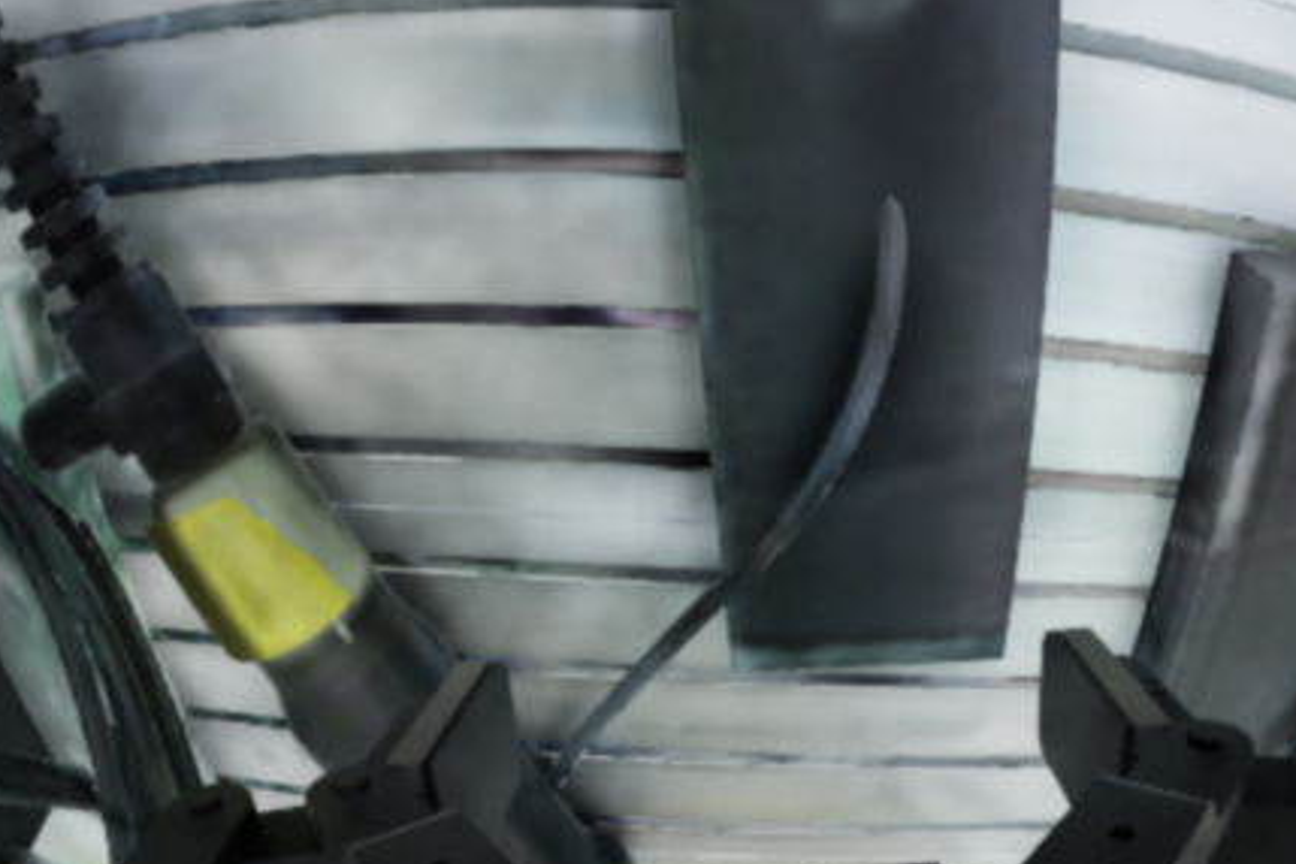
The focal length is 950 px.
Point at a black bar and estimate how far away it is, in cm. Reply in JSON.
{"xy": [826, 110], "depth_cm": 13.3}
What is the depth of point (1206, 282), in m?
0.168
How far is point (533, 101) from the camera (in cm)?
14.8
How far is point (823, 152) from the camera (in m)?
0.137
